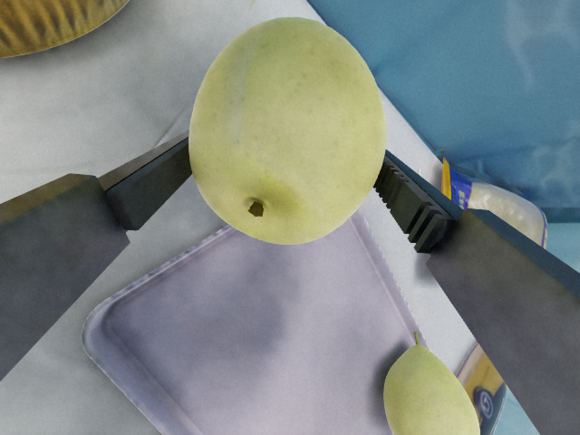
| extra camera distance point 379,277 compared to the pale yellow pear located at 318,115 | 178 mm |
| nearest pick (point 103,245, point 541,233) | point 103,245 |
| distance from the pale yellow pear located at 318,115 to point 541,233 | 418 mm |
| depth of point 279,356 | 169 mm |
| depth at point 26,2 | 93 mm |
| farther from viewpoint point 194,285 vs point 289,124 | point 194,285 |
